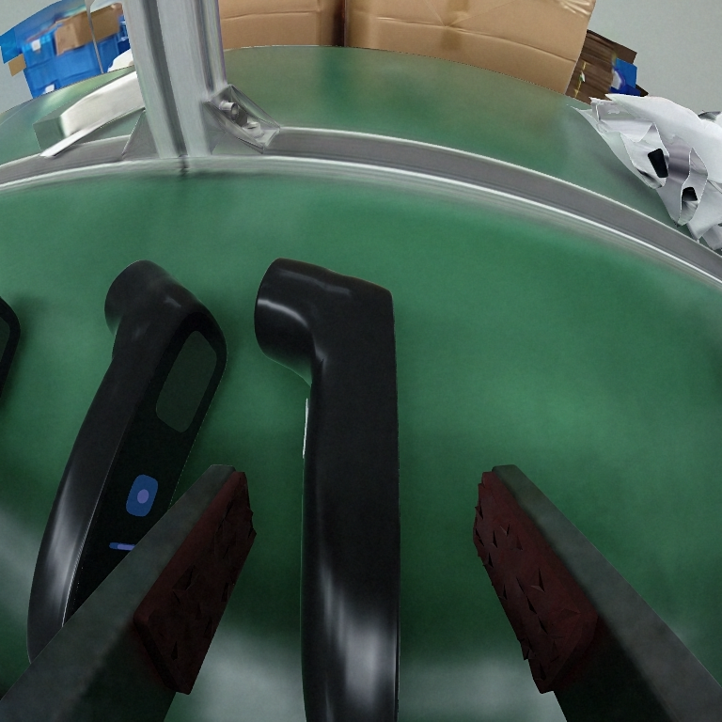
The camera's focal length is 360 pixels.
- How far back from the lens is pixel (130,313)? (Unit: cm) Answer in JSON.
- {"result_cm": 9.3}
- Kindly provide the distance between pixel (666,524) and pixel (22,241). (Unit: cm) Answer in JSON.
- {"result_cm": 40.4}
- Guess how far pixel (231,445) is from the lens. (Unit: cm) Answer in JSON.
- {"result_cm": 11.5}
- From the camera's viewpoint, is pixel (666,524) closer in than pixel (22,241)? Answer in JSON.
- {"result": true}
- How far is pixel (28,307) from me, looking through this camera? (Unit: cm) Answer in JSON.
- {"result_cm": 13.7}
